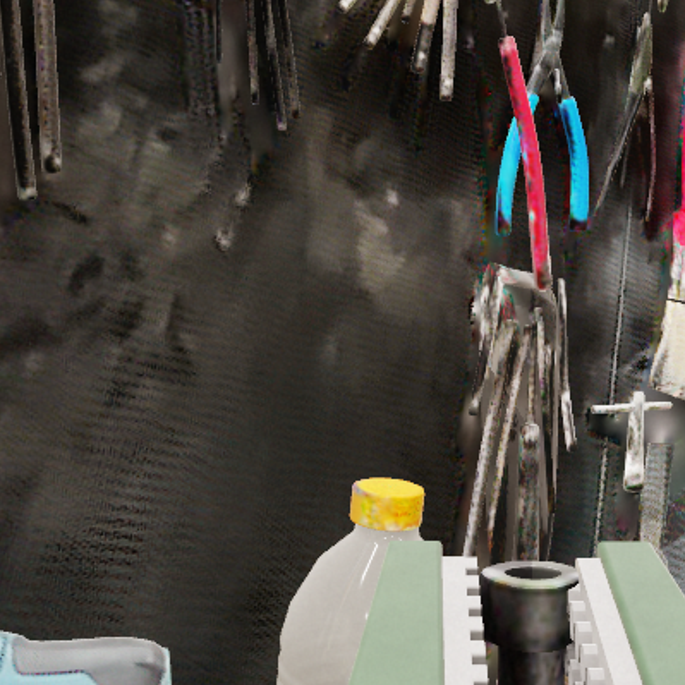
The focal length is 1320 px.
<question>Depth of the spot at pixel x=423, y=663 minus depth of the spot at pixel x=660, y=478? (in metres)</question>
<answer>around -0.72 meters</answer>
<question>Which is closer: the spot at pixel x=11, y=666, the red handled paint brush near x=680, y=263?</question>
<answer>the spot at pixel x=11, y=666</answer>
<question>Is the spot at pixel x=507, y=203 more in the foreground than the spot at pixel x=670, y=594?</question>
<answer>no</answer>
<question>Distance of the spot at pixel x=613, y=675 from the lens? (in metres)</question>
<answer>around 0.09 meters</answer>
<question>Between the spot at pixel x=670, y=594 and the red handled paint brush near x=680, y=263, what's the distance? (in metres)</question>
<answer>around 0.70 meters</answer>
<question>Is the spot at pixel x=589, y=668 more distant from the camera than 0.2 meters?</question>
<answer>no</answer>
